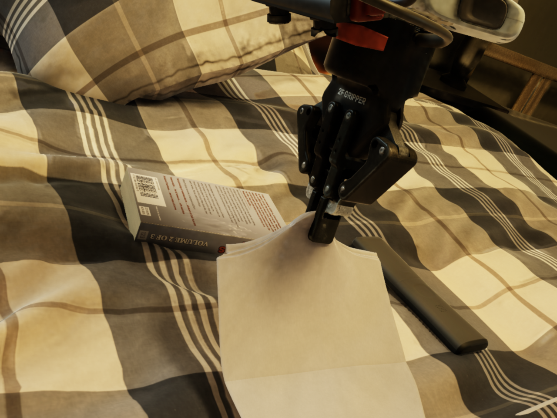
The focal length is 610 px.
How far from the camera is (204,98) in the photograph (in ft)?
3.121

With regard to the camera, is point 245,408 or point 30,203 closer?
point 245,408

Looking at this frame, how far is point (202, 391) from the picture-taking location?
44.7 cm

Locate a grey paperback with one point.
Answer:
(157, 200)

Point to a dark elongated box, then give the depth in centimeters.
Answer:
(421, 297), 67.1 centimeters

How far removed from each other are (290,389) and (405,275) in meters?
0.293

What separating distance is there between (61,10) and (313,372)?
22.72 inches

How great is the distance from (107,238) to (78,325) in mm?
125

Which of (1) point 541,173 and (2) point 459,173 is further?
(1) point 541,173

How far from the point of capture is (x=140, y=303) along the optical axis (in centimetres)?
51.1

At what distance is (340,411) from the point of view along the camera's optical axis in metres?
0.445

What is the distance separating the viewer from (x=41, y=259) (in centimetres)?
51.7

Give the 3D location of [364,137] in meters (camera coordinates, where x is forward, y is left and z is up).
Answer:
(0.442, -0.062, 0.051)

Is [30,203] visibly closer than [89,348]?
No

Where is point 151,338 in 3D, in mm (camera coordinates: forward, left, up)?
(484, 100, -102)

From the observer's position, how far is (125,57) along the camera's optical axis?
0.803 meters

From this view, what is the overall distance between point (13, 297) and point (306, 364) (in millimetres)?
228

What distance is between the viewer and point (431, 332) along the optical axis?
652mm

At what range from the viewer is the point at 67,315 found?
0.460m
